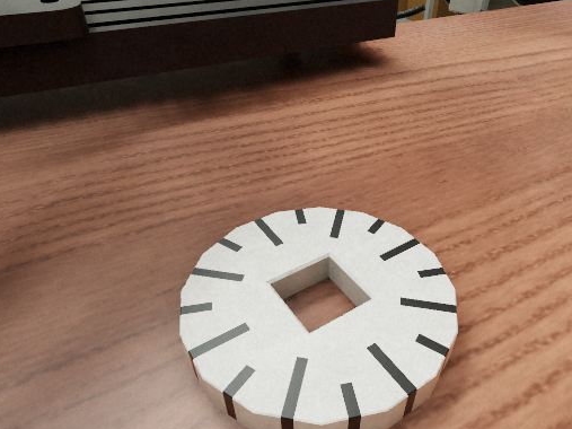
Question: I want to know how far point (105, 11) is from the camera. I need it in cm. Roughly is fine. Just the number.
Answer: 21

Question: Which one's further back, point (301, 305) or point (107, 94)?
Answer: point (107, 94)

Question: Which lies at a shorter distance from the camera: point (371, 154) or point (332, 318)?
Answer: point (332, 318)

Question: Point (247, 106) — depth? I need it in cm. Roughly is fine. Just the number.
Answer: 21

Question: what is distance of point (319, 121) to the camera
I need it in cm. Roughly is fine. Just the number.
Answer: 19

Question: Let me check the distance from point (371, 154) to point (319, 121). I need it in cm. Roughly is fine. Just the number.
Answer: 3

